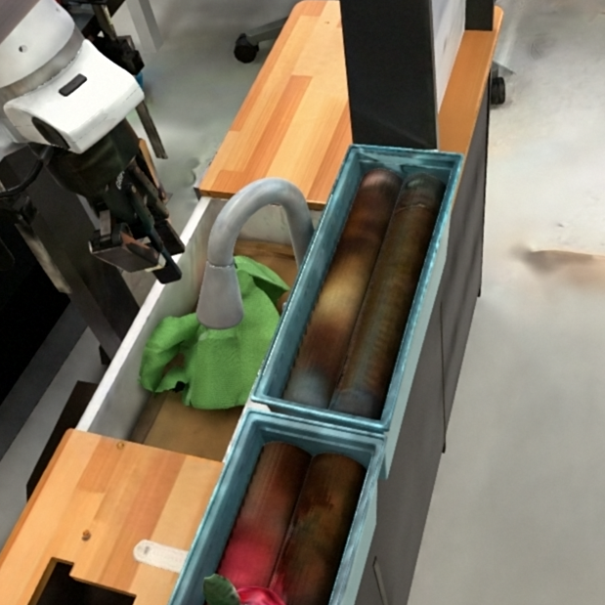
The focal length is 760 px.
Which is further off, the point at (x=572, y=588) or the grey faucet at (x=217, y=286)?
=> the point at (x=572, y=588)
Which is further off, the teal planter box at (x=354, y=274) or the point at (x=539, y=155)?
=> the point at (x=539, y=155)
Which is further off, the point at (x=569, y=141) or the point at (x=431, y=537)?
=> the point at (x=569, y=141)
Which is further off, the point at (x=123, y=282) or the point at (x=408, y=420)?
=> the point at (x=123, y=282)
